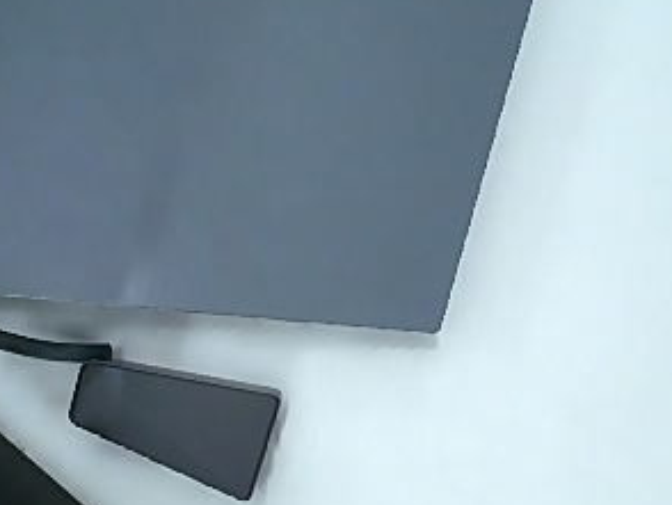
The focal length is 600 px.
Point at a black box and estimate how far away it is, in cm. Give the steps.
Pixel: (181, 417)
Opposite edges: (75, 387), (267, 447)
Apparent size = √((267 - 75)² + (447 - 387)²) = 201 px
Actual size ≈ 5.8 cm
Depth = focal length × actual size / apparent size = 600 × 5.8 / 201 = 17.3 cm
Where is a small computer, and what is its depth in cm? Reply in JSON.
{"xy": [353, 60], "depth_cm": 17.6}
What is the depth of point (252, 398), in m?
0.178
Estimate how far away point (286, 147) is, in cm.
17.6
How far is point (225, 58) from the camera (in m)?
0.174
